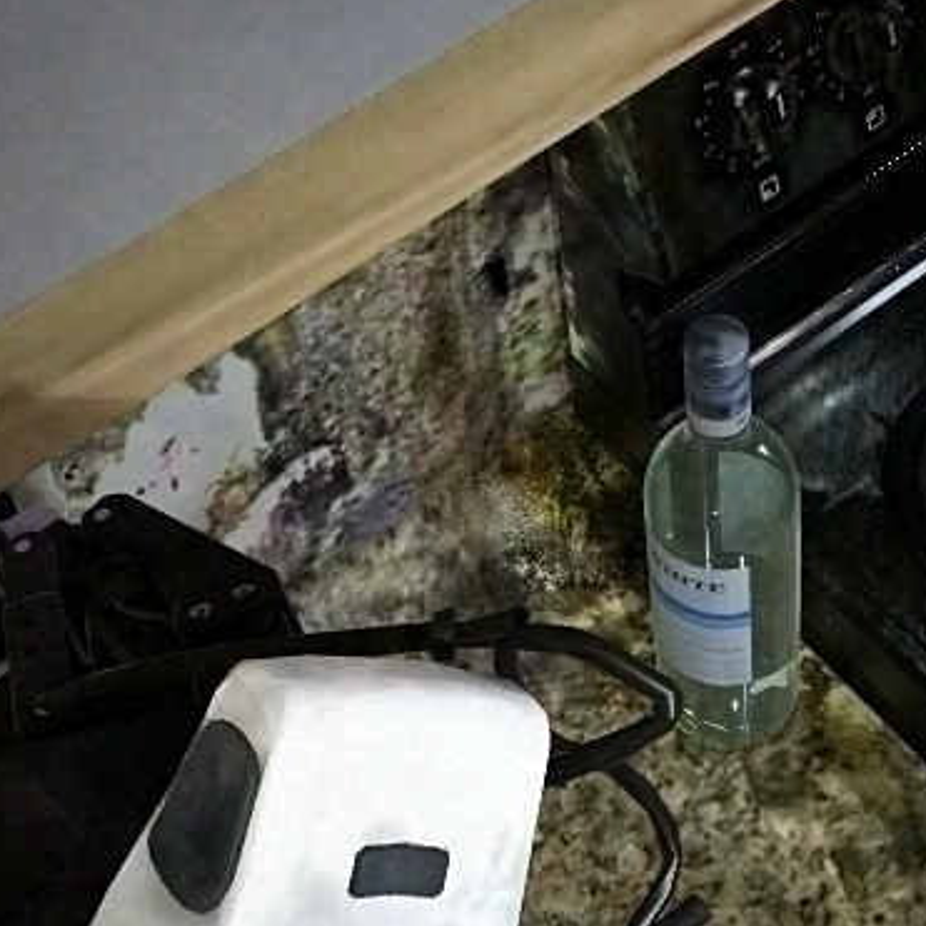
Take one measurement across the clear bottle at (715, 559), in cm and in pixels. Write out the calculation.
True size ≈ 7.4 cm
Endpoints: (648, 559), (801, 559)
Size in pixels = 801 - 648 = 153 px
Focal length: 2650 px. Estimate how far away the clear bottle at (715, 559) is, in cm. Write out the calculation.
Distance from the camera = focal length × true size / size in pixels = 2650 × 7.4 / 153 = 128.2 cm
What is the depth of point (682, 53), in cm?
89.3
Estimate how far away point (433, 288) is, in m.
1.380
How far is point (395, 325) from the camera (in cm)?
137.9
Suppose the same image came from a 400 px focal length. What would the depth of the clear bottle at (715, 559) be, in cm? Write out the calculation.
Distance from the camera = focal length × true size / size in pixels = 400 × 7.4 / 153 = 19.3 cm
